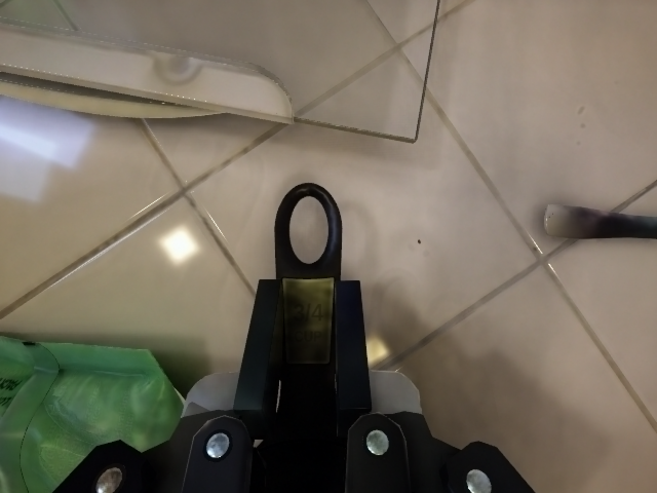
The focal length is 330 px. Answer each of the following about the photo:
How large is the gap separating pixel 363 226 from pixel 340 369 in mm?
75

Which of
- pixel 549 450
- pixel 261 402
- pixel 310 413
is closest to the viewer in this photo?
pixel 261 402

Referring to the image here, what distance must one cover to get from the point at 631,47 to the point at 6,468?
29.1 cm

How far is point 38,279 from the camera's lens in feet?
0.463

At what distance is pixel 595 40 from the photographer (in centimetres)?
14.3

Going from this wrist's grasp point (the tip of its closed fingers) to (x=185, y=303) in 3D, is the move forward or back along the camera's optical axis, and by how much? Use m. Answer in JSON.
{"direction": "forward", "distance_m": 0.035}

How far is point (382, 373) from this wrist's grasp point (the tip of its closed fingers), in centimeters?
3.5

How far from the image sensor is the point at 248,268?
142 mm

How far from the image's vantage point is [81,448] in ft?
0.371

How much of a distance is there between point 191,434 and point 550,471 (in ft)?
0.500

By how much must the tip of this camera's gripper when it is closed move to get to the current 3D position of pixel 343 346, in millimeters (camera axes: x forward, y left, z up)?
(-23, -10, -8)

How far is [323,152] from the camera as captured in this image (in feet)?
0.467

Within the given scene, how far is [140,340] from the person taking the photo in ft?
0.463

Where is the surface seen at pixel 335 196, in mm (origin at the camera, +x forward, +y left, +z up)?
(142, -3, 21)

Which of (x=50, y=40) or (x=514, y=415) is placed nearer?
(x=50, y=40)

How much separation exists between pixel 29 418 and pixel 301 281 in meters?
0.108

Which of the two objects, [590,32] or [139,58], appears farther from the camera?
[590,32]

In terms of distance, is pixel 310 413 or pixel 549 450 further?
pixel 549 450

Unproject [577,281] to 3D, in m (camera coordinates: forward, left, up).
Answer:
(0.142, -0.107, -0.015)

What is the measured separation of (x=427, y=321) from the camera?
0.141 metres

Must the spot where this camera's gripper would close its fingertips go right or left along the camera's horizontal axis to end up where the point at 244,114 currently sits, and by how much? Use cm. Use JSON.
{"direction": "left", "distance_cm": 2.1}

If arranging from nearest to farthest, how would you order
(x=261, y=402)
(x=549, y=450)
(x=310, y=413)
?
(x=261, y=402)
(x=310, y=413)
(x=549, y=450)

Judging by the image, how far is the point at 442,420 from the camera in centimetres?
14.1

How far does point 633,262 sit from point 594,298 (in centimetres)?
2.3

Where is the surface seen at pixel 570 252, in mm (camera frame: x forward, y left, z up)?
(142, -104, -2)

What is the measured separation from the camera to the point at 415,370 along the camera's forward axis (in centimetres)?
14.1

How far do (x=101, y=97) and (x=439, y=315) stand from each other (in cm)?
15.5
